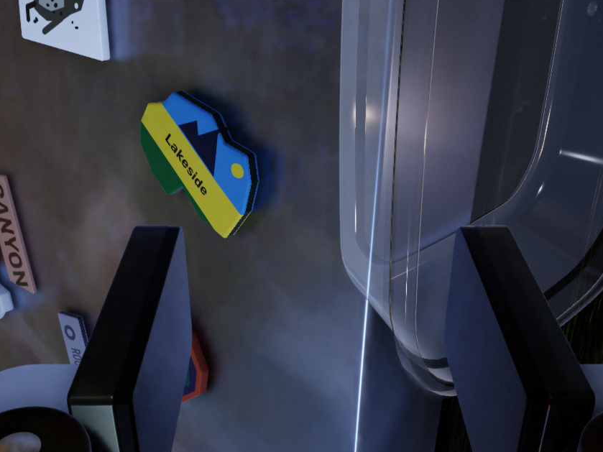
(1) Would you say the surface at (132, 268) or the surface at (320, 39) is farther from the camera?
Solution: the surface at (320, 39)
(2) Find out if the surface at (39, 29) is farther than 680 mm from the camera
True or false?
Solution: false
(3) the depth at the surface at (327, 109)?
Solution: about 256 mm
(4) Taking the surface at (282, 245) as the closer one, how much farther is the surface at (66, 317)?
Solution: about 186 mm
